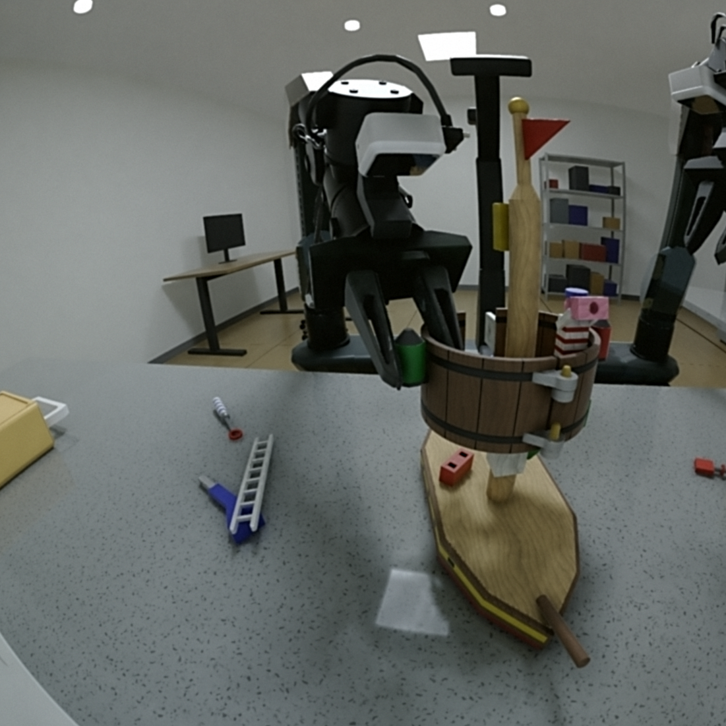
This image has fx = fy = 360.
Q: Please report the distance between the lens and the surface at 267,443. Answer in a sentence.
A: The surface at 267,443 has a depth from the camera of 393mm.
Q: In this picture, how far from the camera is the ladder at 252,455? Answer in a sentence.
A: In this image, the depth of the ladder at 252,455 is roughly 364mm.
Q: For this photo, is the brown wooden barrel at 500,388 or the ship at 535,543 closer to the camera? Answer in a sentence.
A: From the camera's viewpoint, the closer of the brown wooden barrel at 500,388 and the ship at 535,543 is the brown wooden barrel.
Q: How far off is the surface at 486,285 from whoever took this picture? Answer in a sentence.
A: In this image, the depth of the surface at 486,285 is roughly 642mm.
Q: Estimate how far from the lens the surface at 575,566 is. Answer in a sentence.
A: The photo places the surface at 575,566 at a depth of 185mm.
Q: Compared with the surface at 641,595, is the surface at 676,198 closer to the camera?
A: no
